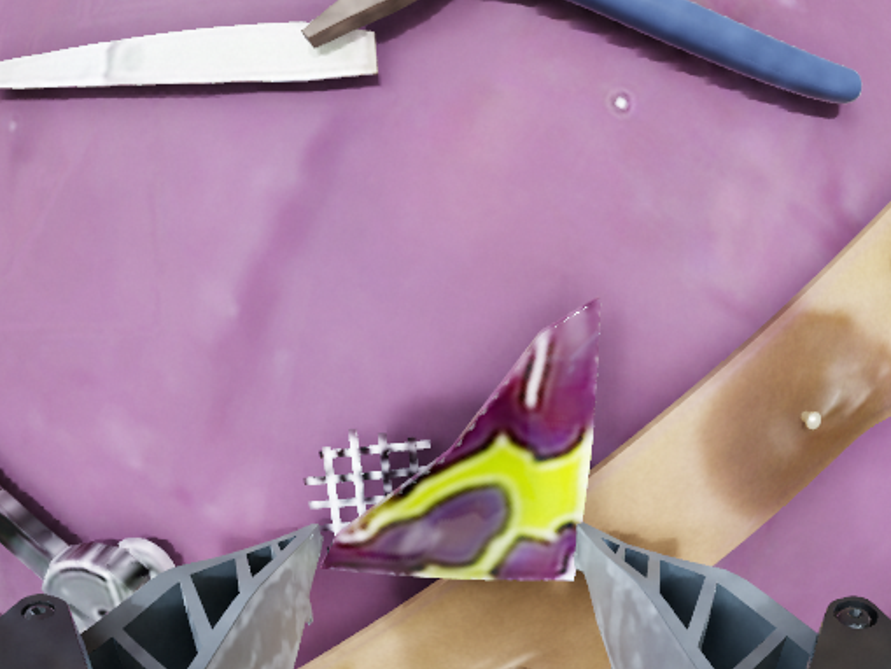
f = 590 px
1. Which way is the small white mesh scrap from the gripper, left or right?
Left.
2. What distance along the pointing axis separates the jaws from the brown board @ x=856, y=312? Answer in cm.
~0.8 cm.
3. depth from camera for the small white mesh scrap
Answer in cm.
~12.5 cm.
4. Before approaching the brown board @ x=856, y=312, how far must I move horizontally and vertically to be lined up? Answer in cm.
Right 9.9 cm, then up 5.2 cm.
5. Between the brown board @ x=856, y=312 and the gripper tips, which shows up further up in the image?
The brown board @ x=856, y=312.
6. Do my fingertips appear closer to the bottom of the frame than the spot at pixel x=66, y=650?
No.
